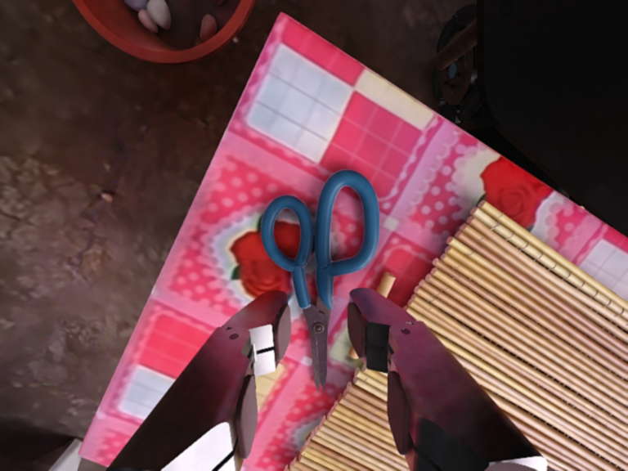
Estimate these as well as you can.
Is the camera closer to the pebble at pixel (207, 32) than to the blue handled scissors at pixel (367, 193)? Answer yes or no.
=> No.
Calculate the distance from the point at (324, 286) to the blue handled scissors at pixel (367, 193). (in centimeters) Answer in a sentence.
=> From the point at (324, 286) to the blue handled scissors at pixel (367, 193) it is 8.1 centimeters.
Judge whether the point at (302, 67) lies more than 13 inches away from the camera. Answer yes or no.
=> No.
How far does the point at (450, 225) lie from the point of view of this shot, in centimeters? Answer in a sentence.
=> From the lens, the point at (450, 225) is about 21.6 centimeters away.
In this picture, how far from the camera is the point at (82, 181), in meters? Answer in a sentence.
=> The z-distance from the camera to the point at (82, 181) is 0.506 meters.
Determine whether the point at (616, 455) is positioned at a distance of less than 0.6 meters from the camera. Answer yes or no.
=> Yes.
